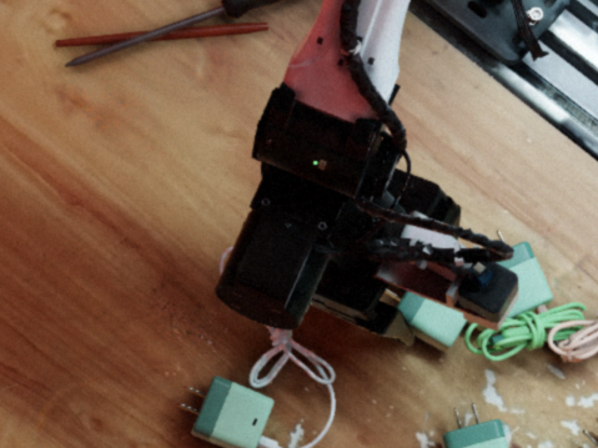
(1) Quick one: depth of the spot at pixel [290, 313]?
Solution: The depth at the spot at pixel [290, 313] is 2.07 m.
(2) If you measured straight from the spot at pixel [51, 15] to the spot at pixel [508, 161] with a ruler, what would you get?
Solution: Measured in 3D, the distance from the spot at pixel [51, 15] to the spot at pixel [508, 161] is 0.34 m.
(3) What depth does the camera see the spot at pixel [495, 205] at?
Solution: From the lens, the spot at pixel [495, 205] is about 2.28 m away.
